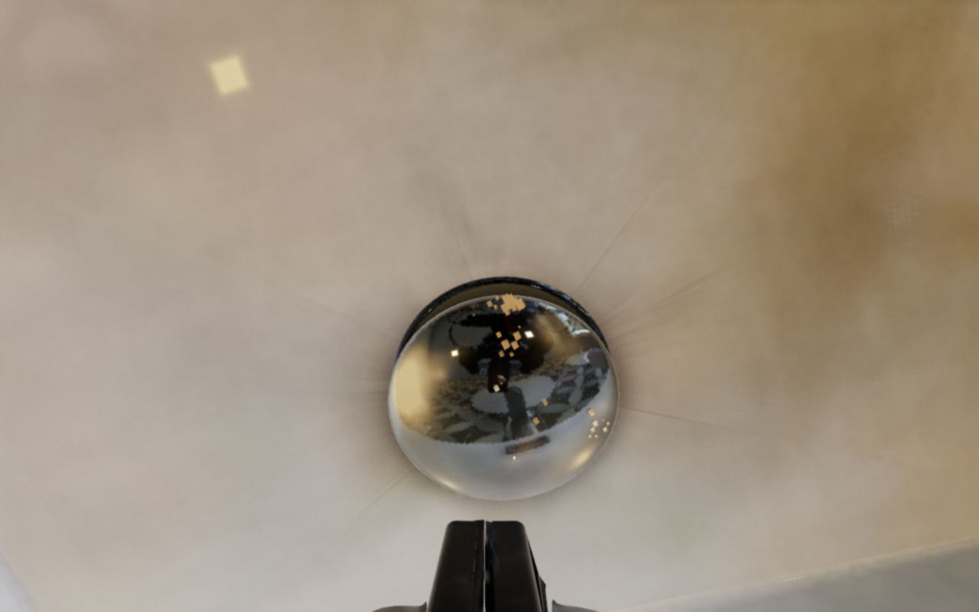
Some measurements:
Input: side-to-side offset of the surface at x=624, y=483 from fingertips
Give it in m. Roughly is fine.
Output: right 0.05m
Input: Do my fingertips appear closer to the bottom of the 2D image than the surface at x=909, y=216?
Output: yes
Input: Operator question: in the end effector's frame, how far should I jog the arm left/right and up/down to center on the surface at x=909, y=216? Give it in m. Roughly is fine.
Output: right 0.12m; up 0.07m
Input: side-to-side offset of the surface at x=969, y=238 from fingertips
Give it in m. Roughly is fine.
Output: right 0.14m
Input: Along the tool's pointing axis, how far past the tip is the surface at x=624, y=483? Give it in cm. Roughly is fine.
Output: 9cm
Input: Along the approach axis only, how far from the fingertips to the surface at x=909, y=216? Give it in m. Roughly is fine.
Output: 0.06m
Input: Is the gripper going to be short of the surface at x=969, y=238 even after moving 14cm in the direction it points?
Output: no
